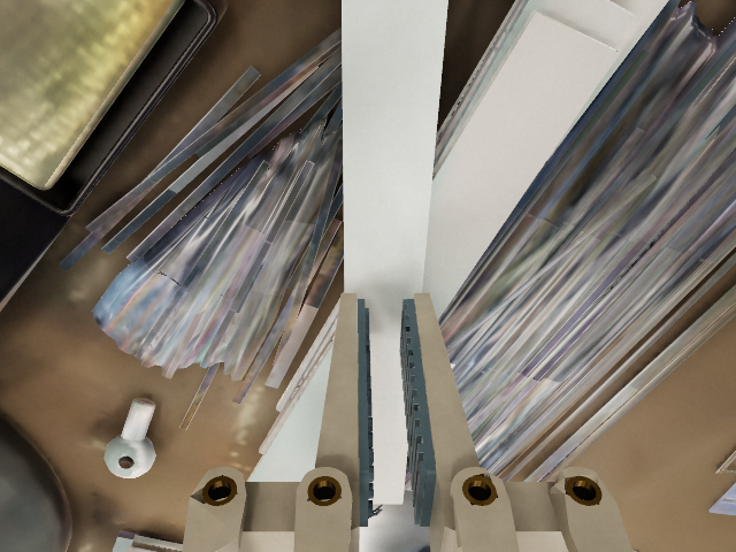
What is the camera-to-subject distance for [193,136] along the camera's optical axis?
0.151 meters

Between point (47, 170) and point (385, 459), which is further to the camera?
point (385, 459)

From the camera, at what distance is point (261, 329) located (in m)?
0.188

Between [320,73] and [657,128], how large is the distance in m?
0.082

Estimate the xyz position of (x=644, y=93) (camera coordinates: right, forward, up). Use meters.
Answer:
(0.065, 0.145, 0.043)

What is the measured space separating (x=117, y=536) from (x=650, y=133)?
25.2 centimetres

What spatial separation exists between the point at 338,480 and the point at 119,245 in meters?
0.100

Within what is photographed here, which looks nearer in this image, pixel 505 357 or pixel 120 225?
pixel 120 225

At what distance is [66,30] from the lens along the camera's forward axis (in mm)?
124

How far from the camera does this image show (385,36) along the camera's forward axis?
0.126 metres

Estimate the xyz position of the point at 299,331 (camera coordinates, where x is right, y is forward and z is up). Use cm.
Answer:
(-2.2, 19.0, -1.7)

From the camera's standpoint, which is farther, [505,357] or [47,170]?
[505,357]

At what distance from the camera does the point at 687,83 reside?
0.470 ft

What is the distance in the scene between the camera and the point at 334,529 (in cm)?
10.1

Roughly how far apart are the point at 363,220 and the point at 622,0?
0.074 meters

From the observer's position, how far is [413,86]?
0.133 metres

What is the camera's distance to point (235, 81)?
144mm
